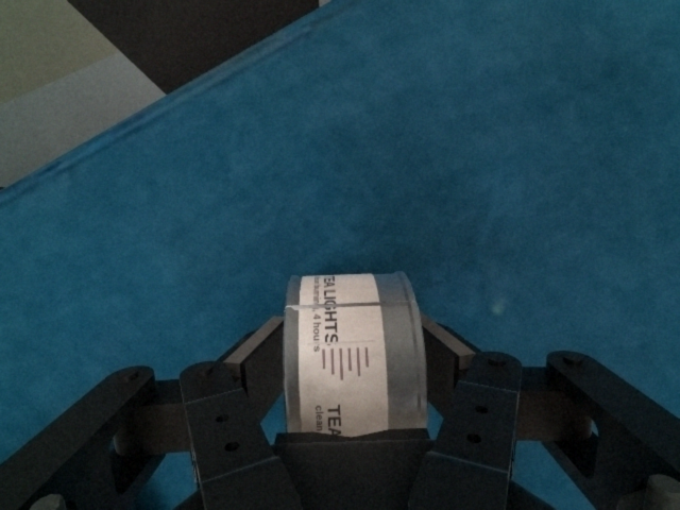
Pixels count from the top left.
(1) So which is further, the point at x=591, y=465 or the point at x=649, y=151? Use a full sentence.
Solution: In terms of distance to the camera, between the point at x=591, y=465 and the point at x=649, y=151 the larger belongs to the point at x=649, y=151.
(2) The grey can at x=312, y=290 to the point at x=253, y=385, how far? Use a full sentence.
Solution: A straight line from the grey can at x=312, y=290 to the point at x=253, y=385 would be 1.2 inches long.
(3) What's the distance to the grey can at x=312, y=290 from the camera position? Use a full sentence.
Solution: The distance between the lens and the grey can at x=312, y=290 is 4.9 inches.
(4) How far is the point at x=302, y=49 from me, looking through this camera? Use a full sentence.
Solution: The range from the camera to the point at x=302, y=49 is 7.1 inches.
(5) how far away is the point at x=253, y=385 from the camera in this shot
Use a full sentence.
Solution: The estimated depth of the point at x=253, y=385 from the camera is 4.7 inches.
